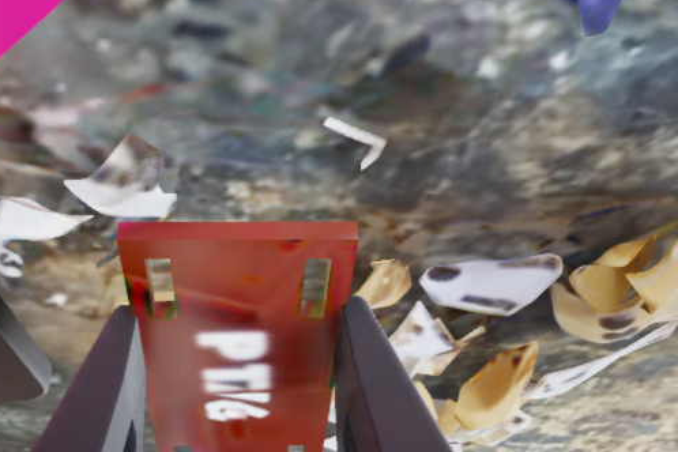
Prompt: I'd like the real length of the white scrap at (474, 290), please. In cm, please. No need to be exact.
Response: That's around 3 cm.

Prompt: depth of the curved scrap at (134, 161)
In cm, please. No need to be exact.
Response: Around 19 cm.

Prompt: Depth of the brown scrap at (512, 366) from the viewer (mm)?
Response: Roughly 250 mm from the viewpoint.

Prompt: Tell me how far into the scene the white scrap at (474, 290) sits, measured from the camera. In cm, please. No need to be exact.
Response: Looks like 22 cm.

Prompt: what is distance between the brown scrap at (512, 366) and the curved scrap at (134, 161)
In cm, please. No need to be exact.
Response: About 13 cm, straight-line.

